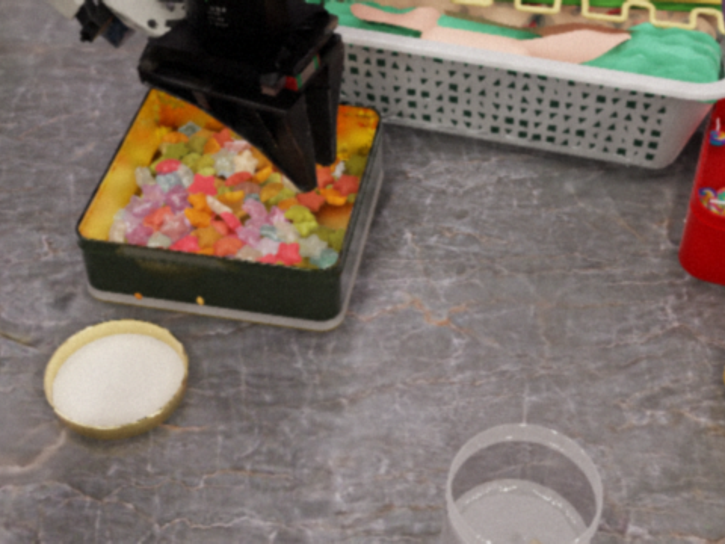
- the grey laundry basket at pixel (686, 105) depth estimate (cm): 77.3
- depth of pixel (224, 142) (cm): 85.3
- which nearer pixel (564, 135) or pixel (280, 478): pixel (280, 478)
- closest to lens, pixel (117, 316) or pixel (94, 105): pixel (117, 316)
